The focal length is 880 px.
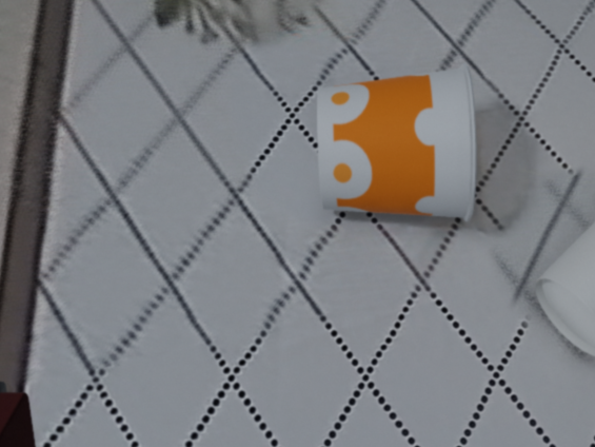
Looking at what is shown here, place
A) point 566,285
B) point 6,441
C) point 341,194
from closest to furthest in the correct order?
point 6,441
point 566,285
point 341,194

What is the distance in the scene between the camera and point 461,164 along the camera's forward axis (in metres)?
0.430

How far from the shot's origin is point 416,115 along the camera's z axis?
0.433 meters

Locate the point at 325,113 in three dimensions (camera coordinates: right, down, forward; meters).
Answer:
(0.014, -0.055, 0.443)

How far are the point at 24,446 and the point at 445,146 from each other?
0.349m

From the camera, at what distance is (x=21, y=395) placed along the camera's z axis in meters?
0.102

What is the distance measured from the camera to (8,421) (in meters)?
0.098

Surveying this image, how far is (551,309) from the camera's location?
46.2cm

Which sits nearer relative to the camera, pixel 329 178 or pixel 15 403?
pixel 15 403

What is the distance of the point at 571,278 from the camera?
42.2cm

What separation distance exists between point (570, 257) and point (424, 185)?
0.081 m

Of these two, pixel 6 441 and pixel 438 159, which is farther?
pixel 438 159

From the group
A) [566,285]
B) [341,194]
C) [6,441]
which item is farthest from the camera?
[341,194]

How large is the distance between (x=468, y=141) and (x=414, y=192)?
37mm

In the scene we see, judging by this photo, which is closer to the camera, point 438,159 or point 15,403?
point 15,403

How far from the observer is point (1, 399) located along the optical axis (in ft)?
0.334

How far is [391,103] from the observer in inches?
17.26

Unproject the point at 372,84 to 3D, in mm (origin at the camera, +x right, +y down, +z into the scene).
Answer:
(39, -71, 453)

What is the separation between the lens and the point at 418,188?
0.440 metres

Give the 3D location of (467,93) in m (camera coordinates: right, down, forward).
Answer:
(0.084, -0.064, 0.433)

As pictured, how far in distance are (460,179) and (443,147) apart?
0.019 metres

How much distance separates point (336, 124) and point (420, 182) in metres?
0.051
